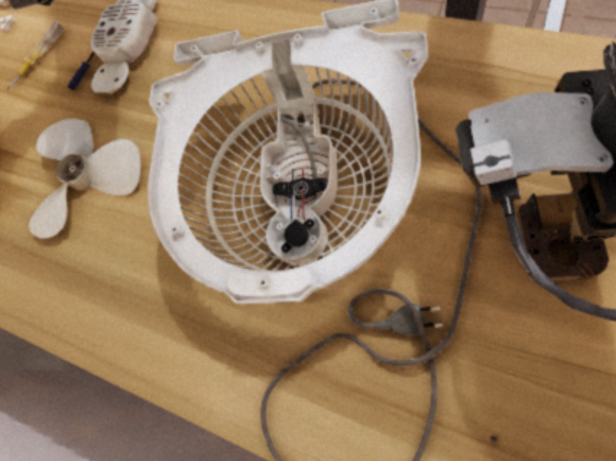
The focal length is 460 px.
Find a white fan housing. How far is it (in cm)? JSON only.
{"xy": [195, 90], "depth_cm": 44.8}
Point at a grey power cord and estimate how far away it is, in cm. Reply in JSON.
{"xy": [404, 320], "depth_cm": 38.7}
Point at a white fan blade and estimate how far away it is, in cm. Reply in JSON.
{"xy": [104, 174], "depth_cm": 52.1}
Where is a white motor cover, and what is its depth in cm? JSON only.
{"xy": [133, 38], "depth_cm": 55.9}
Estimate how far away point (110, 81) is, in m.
0.567
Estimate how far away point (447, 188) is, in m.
0.438
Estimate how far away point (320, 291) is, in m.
0.429
